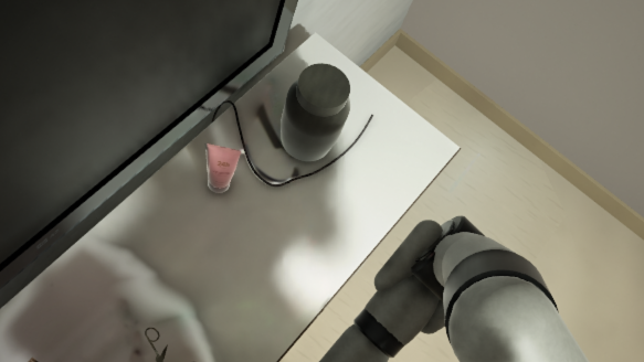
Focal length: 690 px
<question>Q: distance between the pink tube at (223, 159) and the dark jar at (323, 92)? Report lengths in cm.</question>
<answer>18.5 centimeters</answer>
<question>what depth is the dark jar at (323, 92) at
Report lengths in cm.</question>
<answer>106.7 centimeters</answer>
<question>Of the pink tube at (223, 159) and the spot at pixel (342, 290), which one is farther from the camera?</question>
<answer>the spot at pixel (342, 290)</answer>
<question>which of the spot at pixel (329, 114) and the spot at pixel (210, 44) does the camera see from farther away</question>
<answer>the spot at pixel (329, 114)</answer>
